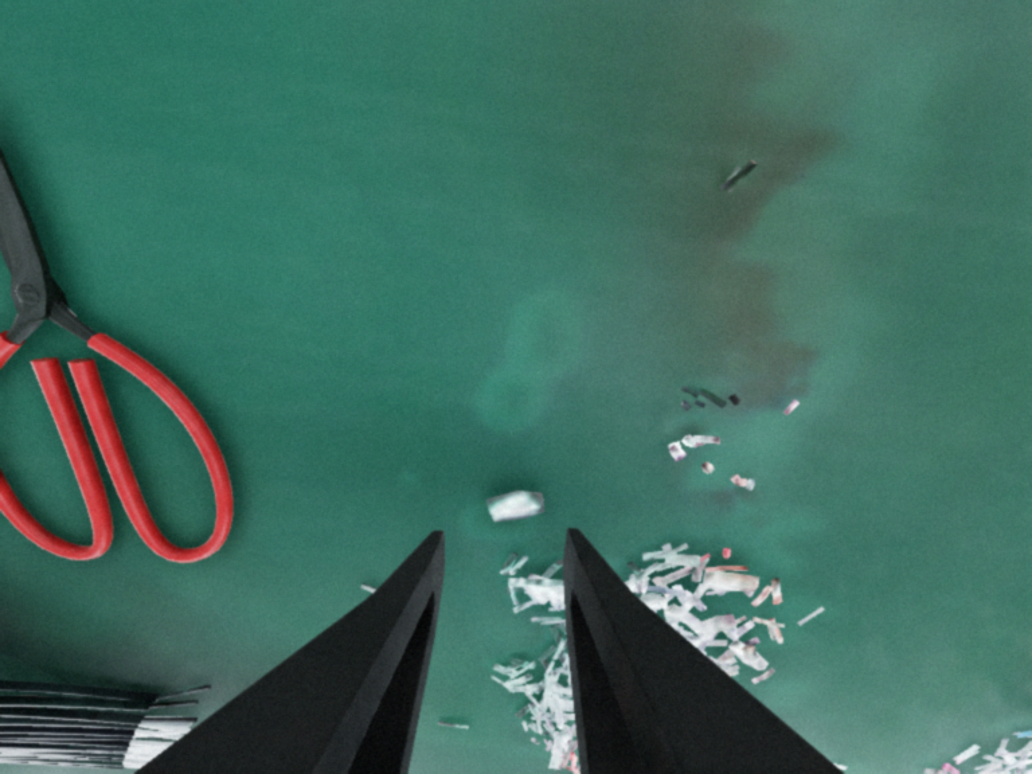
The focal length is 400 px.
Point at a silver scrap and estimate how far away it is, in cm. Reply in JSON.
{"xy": [513, 500], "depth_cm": 13.1}
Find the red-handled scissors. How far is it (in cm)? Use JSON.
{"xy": [26, 246], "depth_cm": 10.4}
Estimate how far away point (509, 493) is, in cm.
13.1
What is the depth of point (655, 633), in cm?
6.4
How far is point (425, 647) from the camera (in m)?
0.092
